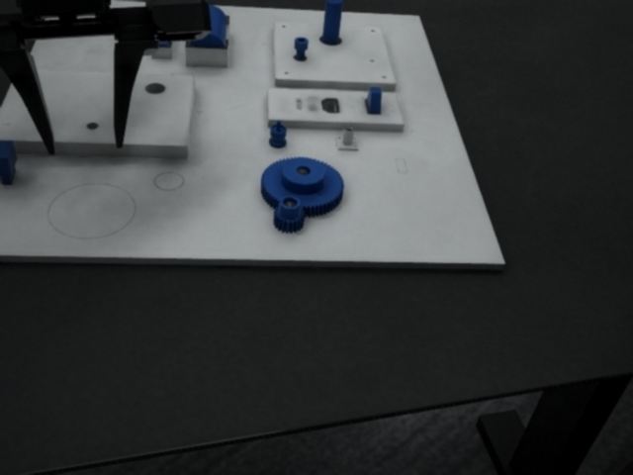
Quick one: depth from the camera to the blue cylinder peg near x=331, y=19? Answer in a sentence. It's roughly 28.7 inches from the lens.
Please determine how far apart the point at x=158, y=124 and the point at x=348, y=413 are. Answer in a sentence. That's roughly 11.5 inches.
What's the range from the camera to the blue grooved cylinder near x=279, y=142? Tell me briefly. Depth: 24.5 inches.
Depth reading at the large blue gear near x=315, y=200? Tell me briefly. About 22.2 inches.
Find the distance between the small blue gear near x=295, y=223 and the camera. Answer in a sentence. The depth is 21.5 inches.
